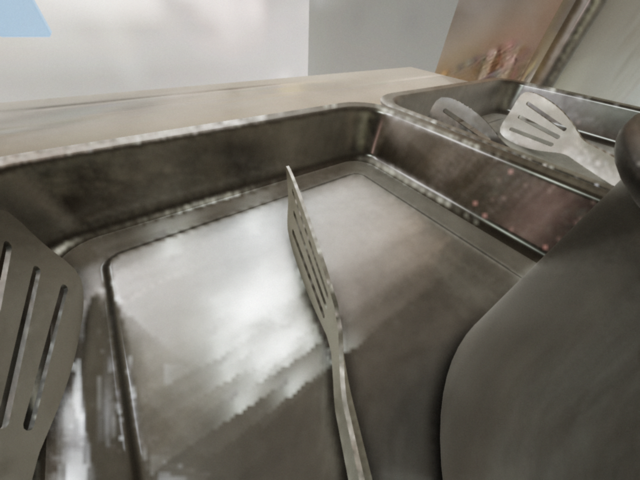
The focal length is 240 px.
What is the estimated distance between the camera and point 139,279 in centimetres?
12.1

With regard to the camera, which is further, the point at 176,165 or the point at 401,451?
the point at 176,165

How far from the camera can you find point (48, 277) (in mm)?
97

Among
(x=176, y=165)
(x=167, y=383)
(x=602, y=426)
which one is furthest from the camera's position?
(x=176, y=165)

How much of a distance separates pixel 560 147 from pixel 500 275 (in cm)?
20.6

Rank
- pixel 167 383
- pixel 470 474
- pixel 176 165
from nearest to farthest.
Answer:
pixel 470 474, pixel 167 383, pixel 176 165

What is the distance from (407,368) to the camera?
98 mm

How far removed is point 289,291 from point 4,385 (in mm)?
91

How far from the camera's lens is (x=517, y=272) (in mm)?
141

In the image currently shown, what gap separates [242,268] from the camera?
5.09 inches

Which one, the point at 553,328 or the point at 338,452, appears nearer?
the point at 553,328

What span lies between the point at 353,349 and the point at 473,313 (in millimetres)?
64

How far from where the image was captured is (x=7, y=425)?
6.4cm

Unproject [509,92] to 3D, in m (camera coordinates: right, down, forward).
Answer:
(0.286, -0.223, 0.363)

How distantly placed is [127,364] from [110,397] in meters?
0.011

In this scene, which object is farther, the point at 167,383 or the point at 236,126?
the point at 236,126

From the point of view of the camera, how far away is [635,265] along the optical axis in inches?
1.43

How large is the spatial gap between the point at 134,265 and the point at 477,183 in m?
0.221

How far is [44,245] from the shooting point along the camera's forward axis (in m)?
0.102

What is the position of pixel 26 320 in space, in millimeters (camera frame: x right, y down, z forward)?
(-100, 27, 82)

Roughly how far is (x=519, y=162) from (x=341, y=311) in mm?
150

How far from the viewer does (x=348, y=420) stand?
0.062 metres

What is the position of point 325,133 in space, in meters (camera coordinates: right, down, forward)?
(0.005, -0.094, 0.212)
